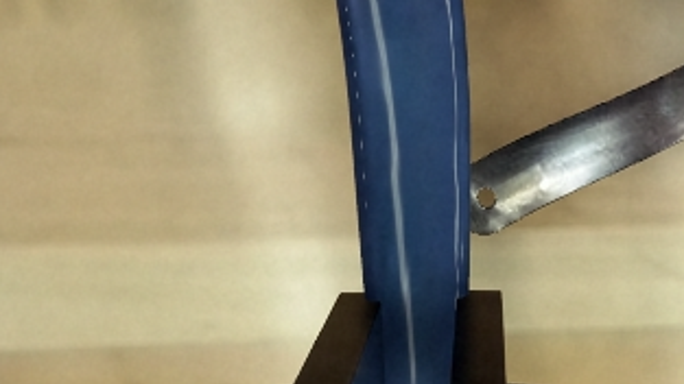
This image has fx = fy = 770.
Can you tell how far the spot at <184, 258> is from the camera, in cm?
19.9 centimetres
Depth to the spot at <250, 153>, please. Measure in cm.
19.0 centimetres
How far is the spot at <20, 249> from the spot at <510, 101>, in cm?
12.5 centimetres
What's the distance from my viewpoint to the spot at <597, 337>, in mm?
186 millimetres
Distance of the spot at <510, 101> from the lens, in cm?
17.7 centimetres
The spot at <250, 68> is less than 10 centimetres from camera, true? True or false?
false
